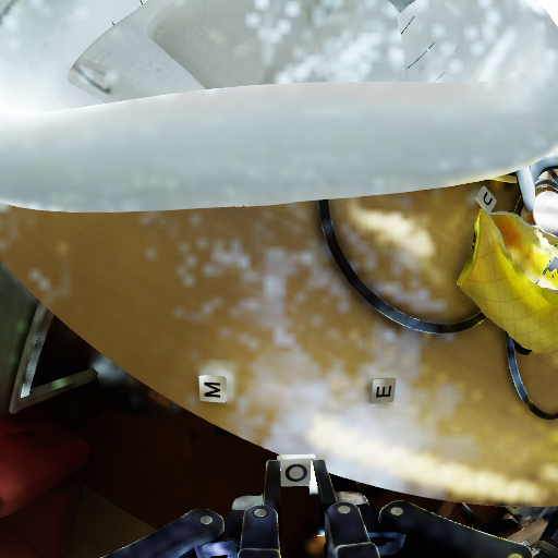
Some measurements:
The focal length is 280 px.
Find the depth of the black cable at pixel (391, 315).
Answer: around 0.175 metres
the depth at the yellow bag at pixel (489, 273)?
Answer: around 0.156 metres
Estimate how far the yellow bag at pixel (489, 273) lies from the black cable at pixel (391, 315) in the physical scene.
Answer: around 0.079 metres
Is the surface at (252, 366) in front of the surface at (308, 535), as seen from the camera?
Answer: yes
